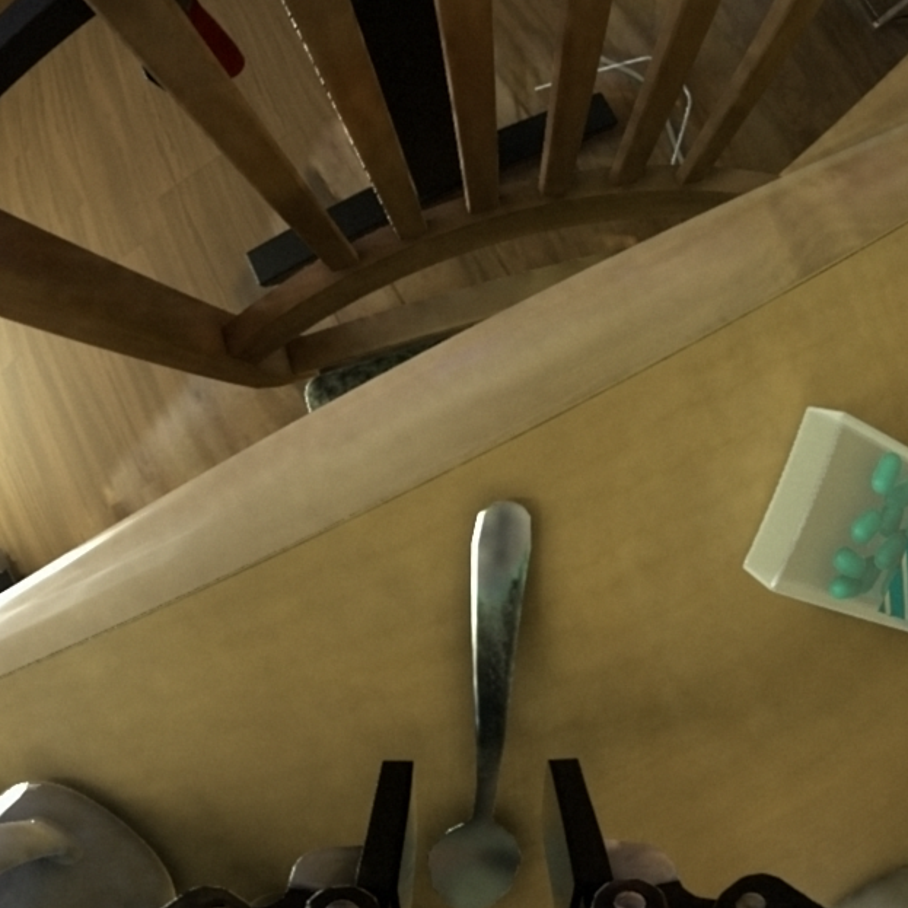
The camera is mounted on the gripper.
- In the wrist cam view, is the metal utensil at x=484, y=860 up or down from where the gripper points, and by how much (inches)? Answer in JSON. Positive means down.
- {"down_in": 2.1}
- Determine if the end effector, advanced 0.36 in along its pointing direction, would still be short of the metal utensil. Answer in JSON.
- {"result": true}
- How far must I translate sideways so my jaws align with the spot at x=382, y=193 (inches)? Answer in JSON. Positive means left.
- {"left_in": 1.7}
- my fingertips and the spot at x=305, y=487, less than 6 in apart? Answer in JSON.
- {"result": true}
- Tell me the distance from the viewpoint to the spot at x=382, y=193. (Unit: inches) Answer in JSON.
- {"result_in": 10.2}
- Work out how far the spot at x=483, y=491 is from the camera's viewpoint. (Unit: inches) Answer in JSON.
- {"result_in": 4.7}
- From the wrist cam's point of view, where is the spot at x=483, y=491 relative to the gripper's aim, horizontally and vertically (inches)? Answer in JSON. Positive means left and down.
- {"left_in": 0.0, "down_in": -2.6}
